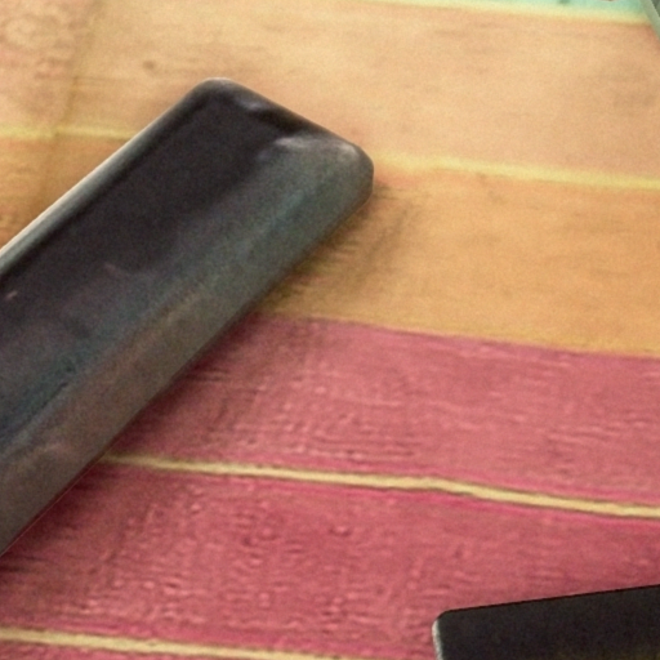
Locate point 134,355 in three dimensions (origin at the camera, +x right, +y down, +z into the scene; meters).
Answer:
(-0.038, 0.005, 0.725)

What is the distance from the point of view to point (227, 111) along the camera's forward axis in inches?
30.12

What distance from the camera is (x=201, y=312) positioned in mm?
734

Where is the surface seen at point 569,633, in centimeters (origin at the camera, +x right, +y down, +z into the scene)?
(4.4, 5.5, 67.7)

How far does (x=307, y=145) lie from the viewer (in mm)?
759

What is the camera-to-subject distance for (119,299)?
0.73 meters

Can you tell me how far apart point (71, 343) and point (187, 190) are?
0.05m

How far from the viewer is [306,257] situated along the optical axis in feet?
2.48

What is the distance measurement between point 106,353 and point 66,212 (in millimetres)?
39

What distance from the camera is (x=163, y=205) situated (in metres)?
0.74

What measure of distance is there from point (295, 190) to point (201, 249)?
26 mm

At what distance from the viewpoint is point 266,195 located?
749 millimetres

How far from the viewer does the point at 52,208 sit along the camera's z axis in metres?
0.75

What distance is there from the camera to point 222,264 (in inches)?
29.07

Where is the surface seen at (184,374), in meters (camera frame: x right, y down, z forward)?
(-0.029, 0.009, 0.737)
